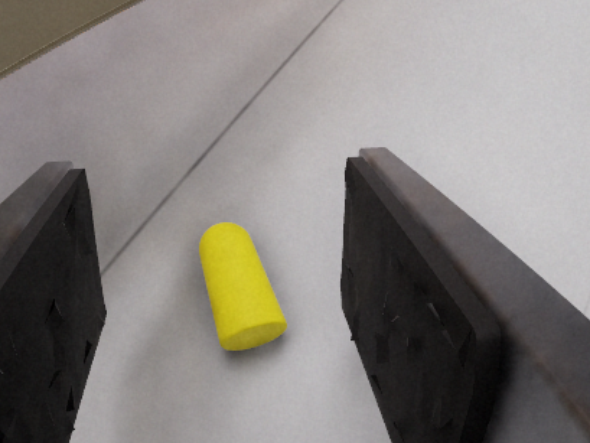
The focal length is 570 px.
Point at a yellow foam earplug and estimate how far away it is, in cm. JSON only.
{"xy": [234, 267], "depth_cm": 10.2}
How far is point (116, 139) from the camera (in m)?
0.13
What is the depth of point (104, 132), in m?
0.13
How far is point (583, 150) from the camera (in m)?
0.13
